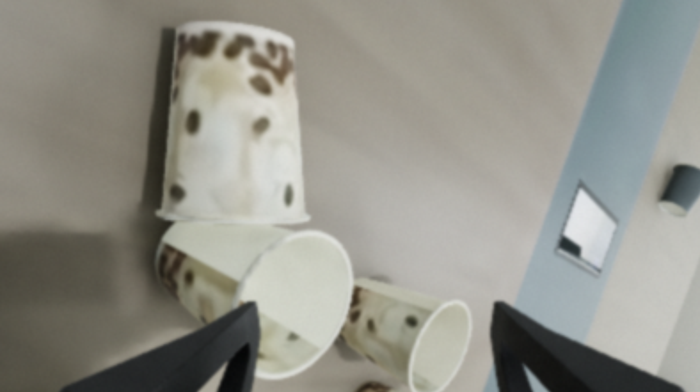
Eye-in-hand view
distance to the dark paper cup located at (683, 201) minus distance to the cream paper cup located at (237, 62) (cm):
80.6
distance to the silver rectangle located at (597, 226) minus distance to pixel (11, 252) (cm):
59.6
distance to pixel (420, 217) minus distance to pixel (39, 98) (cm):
22.8
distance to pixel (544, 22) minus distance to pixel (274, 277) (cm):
24.4
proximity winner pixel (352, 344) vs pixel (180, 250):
pixel (180, 250)
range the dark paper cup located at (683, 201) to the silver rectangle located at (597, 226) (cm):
35.5
